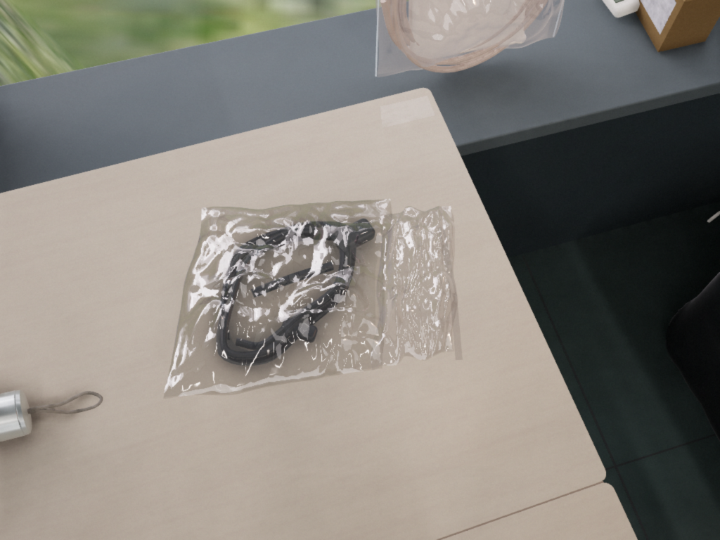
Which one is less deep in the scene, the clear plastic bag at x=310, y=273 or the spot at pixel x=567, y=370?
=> the clear plastic bag at x=310, y=273
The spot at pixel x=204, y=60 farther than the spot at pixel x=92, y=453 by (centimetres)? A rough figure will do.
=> 59 centimetres
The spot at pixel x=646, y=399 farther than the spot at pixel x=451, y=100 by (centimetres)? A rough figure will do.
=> 28 centimetres
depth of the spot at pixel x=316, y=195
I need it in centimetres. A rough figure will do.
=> 86 centimetres
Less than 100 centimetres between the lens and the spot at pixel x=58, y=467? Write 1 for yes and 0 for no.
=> 1
